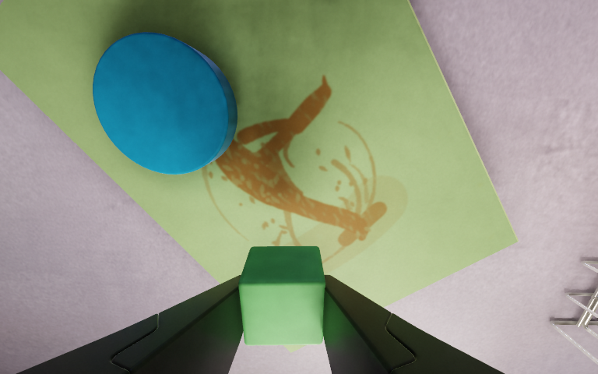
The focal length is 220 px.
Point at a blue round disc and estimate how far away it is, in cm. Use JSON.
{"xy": [137, 87], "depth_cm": 8.5}
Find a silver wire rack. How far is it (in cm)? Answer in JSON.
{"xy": [583, 321], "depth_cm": 17.7}
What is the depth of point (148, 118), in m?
0.088
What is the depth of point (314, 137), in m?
0.105
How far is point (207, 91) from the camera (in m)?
0.085
